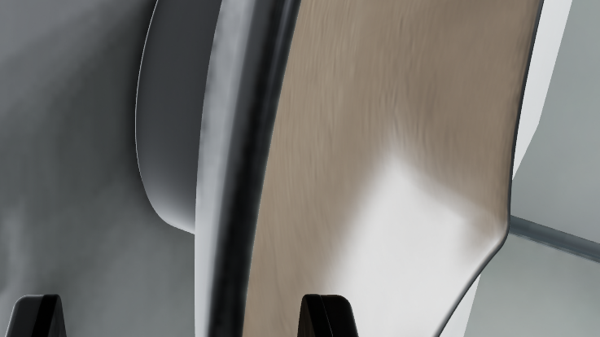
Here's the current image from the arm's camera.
> How far does the TCP still need to travel forward to reach the level of the surface at (277, 291) (cm)?
5.4
> hmm, the surface at (277, 291)... left of my hand or right?
right
> What is the projected distance from the fingertips to the surface at (472, 216) along the approach direction (cm)?
13.1
> Test item: indicate whether the surface at (472, 216) is located left or right of the gripper.
right
